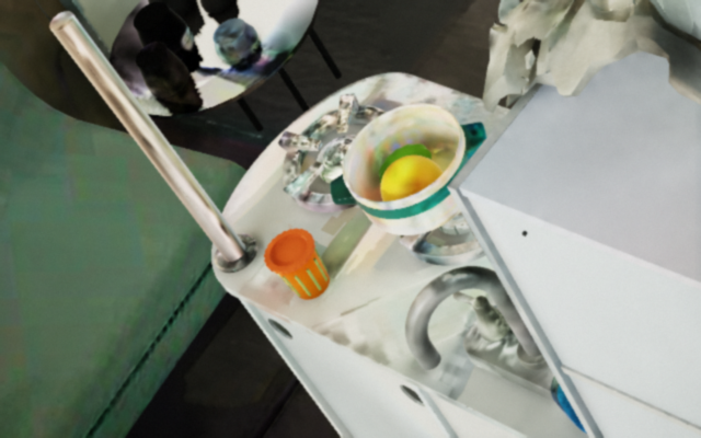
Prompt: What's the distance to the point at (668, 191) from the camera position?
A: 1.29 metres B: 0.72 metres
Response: A

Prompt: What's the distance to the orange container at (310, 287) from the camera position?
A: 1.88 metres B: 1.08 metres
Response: A

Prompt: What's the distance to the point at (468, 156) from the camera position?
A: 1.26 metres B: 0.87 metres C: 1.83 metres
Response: C

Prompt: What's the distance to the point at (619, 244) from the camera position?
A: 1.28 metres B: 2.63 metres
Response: A

